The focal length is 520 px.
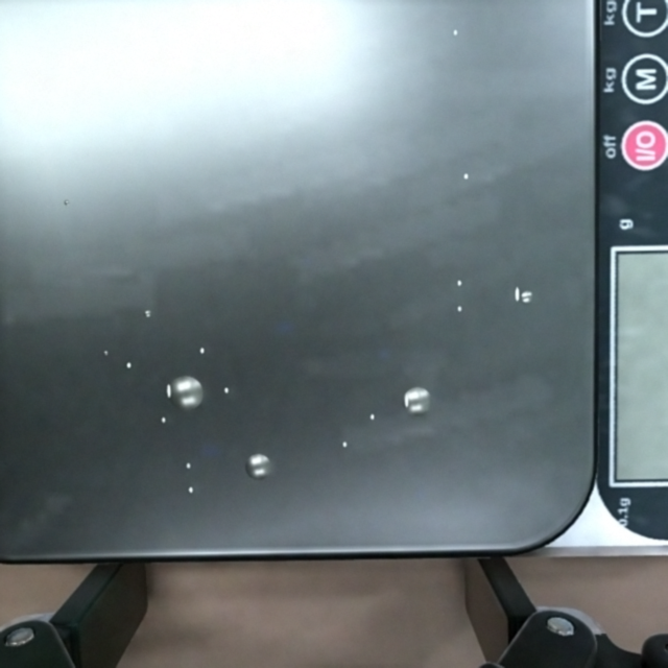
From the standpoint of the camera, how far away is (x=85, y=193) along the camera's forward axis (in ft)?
0.35

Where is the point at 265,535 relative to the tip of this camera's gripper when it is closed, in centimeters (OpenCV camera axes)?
(-0.7, -2.1, -4.5)

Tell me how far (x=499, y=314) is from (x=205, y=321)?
60mm

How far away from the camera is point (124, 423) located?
0.354 feet

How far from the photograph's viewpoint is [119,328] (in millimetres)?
107

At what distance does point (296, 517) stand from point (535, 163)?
0.09 meters

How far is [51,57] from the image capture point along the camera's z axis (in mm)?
105

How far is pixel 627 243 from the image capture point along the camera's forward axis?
118mm

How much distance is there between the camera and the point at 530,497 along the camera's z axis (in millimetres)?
108

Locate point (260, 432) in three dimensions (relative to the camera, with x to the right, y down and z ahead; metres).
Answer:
(-0.015, 0.020, 0.108)

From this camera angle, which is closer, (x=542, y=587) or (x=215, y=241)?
(x=215, y=241)

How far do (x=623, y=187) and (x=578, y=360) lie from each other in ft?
0.14

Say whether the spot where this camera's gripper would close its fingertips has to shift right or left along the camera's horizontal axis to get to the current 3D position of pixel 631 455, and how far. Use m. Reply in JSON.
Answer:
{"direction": "right", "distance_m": 0.076}

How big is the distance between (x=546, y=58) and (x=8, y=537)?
14.7 cm

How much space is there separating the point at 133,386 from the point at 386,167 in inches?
2.69

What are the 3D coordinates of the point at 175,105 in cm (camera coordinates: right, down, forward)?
(-3.2, -4.6, 10.5)

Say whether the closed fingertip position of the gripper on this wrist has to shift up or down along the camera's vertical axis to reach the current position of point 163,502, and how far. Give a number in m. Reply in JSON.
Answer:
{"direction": "up", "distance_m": 0.028}

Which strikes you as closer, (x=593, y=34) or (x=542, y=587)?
(x=593, y=34)

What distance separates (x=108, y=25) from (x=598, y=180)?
10.3 centimetres

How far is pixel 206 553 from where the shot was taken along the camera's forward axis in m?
0.11

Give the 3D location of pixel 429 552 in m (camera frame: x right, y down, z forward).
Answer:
(0.020, 0.046, 0.109)

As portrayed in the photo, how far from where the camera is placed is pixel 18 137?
10.5 centimetres

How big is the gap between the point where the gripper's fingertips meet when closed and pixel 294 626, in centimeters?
2.1

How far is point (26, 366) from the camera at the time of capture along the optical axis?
108 mm
